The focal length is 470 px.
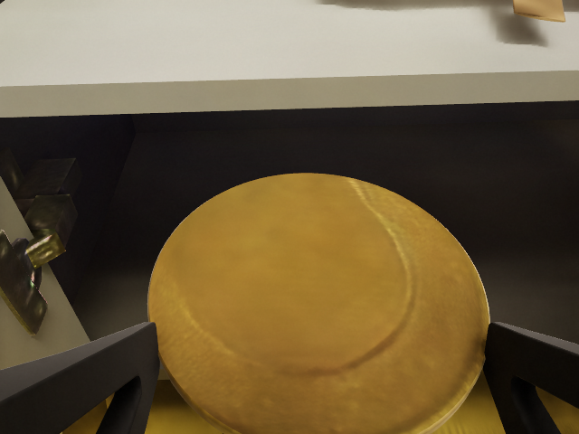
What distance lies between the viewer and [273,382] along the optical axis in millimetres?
114

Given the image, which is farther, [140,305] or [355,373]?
[140,305]

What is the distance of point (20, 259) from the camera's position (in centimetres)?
23.8

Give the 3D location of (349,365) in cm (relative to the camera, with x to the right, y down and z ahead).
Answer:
(1.5, 3.8, 11.8)

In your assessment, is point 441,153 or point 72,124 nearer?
point 72,124

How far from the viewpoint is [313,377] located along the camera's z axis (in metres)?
0.115

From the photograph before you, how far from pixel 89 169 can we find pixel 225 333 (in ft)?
1.042

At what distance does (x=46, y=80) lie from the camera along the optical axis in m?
0.198

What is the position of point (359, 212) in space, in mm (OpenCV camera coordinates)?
(24, -1, 158)

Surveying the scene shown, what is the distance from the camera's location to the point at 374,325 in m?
0.126

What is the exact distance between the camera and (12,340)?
9.10 inches

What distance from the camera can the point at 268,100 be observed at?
0.669ft

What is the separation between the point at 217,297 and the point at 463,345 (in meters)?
0.068

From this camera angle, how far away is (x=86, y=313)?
0.349 m

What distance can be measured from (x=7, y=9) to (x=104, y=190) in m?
0.188

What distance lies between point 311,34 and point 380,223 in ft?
0.402

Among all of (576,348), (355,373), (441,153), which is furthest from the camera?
(441,153)
